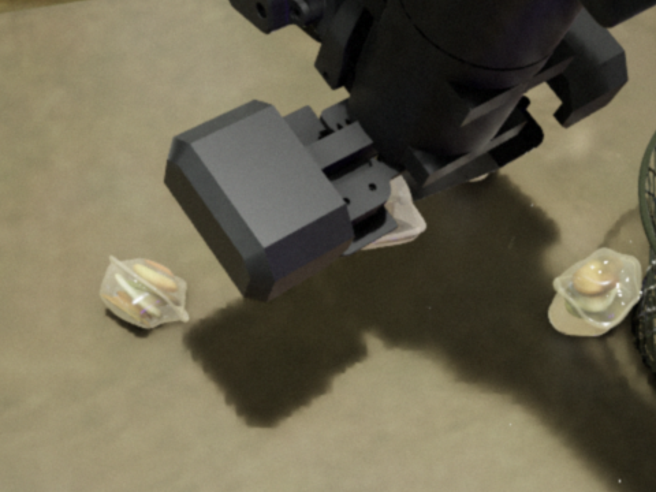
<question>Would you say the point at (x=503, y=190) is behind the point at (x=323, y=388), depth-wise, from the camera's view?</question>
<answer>yes</answer>
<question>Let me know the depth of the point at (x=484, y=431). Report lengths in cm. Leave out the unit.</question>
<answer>45.4</answer>
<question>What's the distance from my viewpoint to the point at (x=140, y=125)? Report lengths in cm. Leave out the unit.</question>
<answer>58.5</answer>
